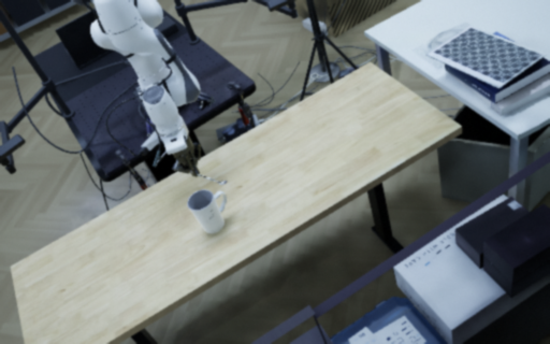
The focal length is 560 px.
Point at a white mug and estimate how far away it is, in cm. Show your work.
Pixel: (198, 201)
Edge pixels: (204, 229), (208, 190)
Span in the image = √((208 − 204)² + (229 − 190)²) = 39 px
Physical span ≈ 12.4 cm
Depth = focal length × physical span ÷ span in the image = 560 × 12.4 ÷ 39 = 178.1 cm
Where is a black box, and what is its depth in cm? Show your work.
Pixel: (518, 258)
Edge pixels: (511, 223), (538, 267)
Span in the image = √((538 − 511)² + (267 − 223)²) = 52 px
Physical span ≈ 13.0 cm
Depth = focal length × physical span ÷ span in the image = 560 × 13.0 ÷ 52 = 140.0 cm
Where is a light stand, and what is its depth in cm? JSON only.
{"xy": [318, 37], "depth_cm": 285.5}
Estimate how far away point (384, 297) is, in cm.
222.4
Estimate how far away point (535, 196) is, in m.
2.269
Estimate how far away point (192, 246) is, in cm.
175.6
